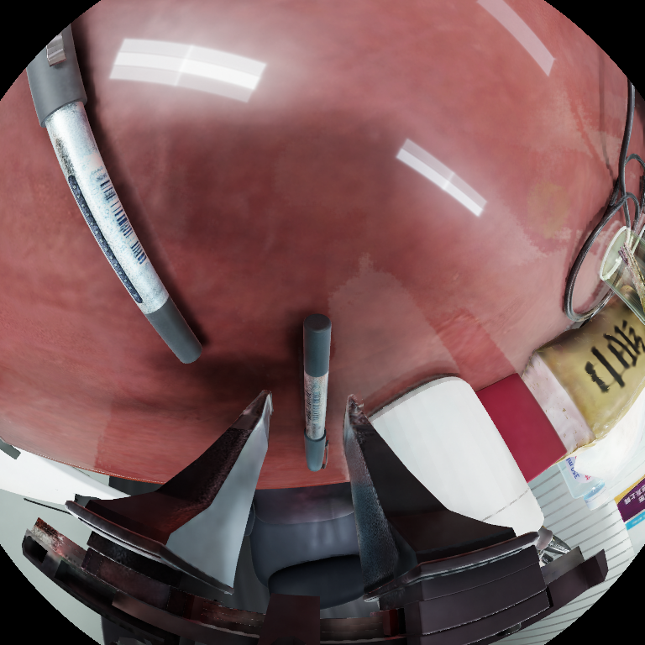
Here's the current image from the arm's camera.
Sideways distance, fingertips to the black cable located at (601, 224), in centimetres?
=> right by 15.0
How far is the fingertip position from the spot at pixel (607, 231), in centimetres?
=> 20.9
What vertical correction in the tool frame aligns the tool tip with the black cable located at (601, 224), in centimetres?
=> up by 8.8
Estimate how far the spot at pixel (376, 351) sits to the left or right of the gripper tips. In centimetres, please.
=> right by 2.8
